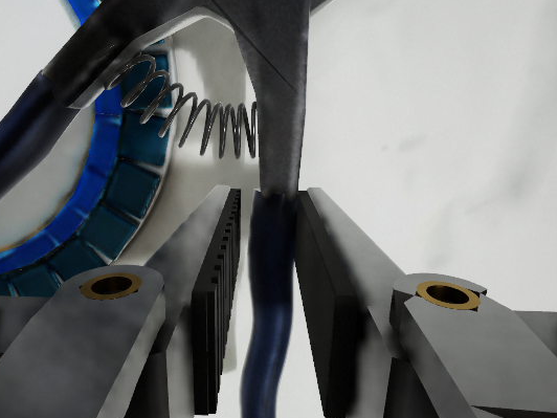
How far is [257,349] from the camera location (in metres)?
0.11

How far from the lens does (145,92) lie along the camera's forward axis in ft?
0.48

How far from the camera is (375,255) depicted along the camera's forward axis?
0.06 meters

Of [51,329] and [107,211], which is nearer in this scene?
[51,329]

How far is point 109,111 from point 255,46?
81 mm

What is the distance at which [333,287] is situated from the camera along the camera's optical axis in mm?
53

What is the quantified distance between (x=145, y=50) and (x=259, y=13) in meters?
0.07

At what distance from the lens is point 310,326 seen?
73 mm

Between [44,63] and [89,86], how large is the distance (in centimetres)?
7.2

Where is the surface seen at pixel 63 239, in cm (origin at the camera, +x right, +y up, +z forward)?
(-9.1, -1.3, 15.7)

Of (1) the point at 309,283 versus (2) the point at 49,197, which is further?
(2) the point at 49,197

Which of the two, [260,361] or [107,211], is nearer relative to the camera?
[260,361]

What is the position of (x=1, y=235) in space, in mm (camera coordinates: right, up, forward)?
(-119, -11, 158)

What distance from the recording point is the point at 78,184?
15.1cm

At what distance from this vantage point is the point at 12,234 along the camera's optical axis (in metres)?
0.16

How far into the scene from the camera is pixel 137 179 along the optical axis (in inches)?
6.07
